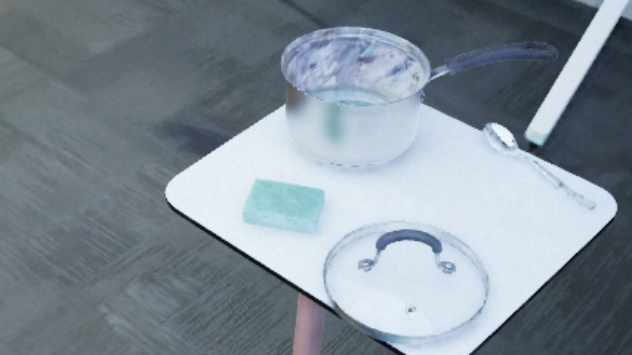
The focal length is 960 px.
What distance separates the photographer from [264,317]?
5.849 feet

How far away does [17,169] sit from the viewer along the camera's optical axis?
2.10 meters

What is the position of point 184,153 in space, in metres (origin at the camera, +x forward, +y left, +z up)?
(2.163, 0.296, 0.055)

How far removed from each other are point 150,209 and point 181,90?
1.467ft

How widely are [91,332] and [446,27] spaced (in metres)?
1.38

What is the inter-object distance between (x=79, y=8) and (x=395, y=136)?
177.6 centimetres

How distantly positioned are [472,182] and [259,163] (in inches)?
9.84

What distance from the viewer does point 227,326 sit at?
1.76 m

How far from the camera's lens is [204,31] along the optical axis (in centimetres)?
258.5

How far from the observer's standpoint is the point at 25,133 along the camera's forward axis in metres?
2.20

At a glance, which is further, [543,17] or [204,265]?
[543,17]

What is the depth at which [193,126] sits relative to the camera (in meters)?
2.24

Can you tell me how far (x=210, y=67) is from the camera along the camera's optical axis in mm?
2447

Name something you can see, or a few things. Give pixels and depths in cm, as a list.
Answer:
- silver pot (360,116): 107.1 cm
- glass pot lid (376,296): 93.5 cm
- green sponge (284,207): 104.3 cm
- silver spoon (501,139): 117.7 cm

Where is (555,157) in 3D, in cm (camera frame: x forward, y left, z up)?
(219.9, -54.8, 4.6)

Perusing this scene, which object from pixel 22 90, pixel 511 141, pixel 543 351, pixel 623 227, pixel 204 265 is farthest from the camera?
pixel 22 90

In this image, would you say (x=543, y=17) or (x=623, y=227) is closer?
(x=623, y=227)

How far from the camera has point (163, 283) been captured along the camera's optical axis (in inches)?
72.52
